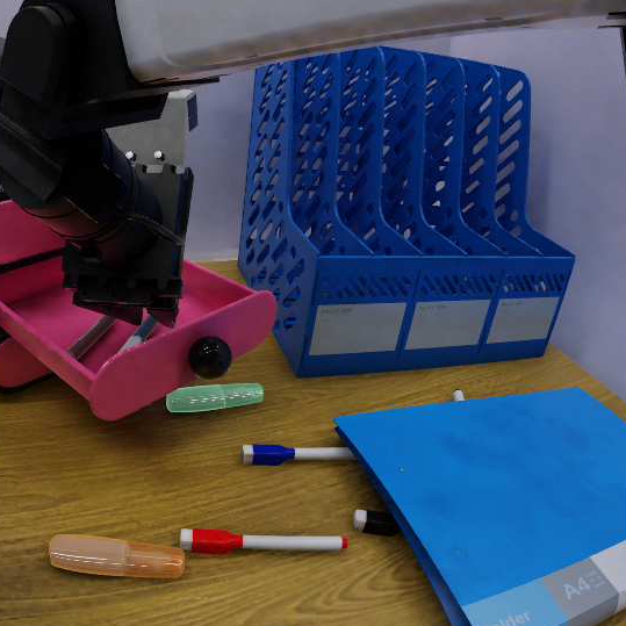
**Please estimate how far the blue file rack at pixel column 432, row 318 lies from the blue binder at pixel column 544, row 554. (Unit: mm) Digits only.**
268

**Estimate how far the orange highlighter at pixel column 103, row 556 lies from pixel column 562, row 80 in the physical scene. (Unit: mm) Digits only.**
721

**Please tell me the depth of the blue file rack at pixel column 432, row 318 as seen from the camera. (Unit: mm) Digits only.**
572

**What's the depth to pixel column 583, row 23? (Unit: mm) Digits only.**
161

**Estimate how far from the lens the orange highlighter at pixel column 103, row 556 is. (Unit: mm) Digits only.**
316

